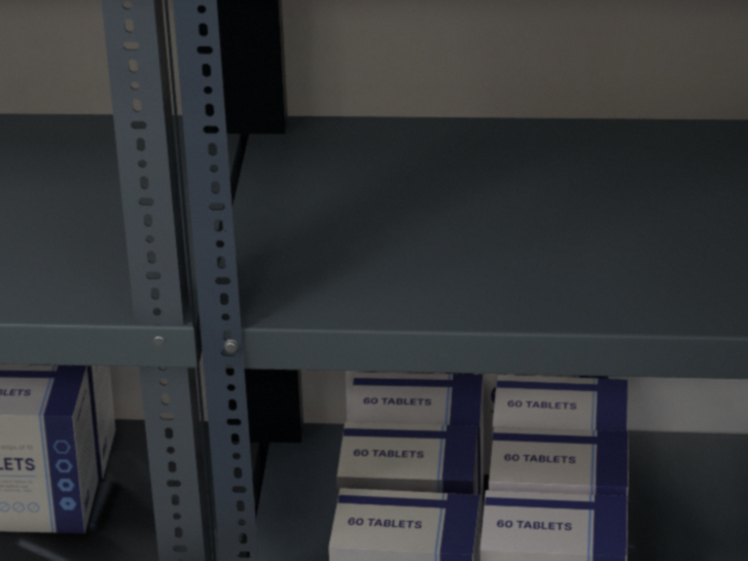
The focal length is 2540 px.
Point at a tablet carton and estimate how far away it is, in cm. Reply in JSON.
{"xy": [541, 409], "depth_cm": 259.7}
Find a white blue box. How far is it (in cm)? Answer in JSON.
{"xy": [31, 440], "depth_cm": 261.7}
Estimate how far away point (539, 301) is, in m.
2.30
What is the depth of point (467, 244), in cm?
239.3
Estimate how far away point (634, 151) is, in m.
2.53
